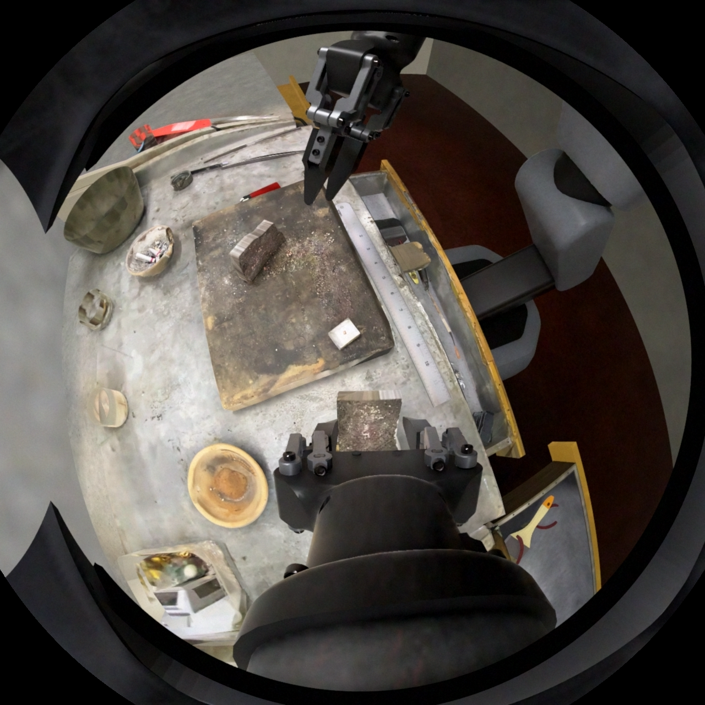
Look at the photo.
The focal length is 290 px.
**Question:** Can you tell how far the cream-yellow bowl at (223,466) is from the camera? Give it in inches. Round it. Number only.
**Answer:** 12

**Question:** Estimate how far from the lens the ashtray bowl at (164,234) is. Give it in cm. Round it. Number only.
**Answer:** 36

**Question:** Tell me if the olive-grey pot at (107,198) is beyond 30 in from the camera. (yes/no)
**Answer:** No

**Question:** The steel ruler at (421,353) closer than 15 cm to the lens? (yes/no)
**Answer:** No

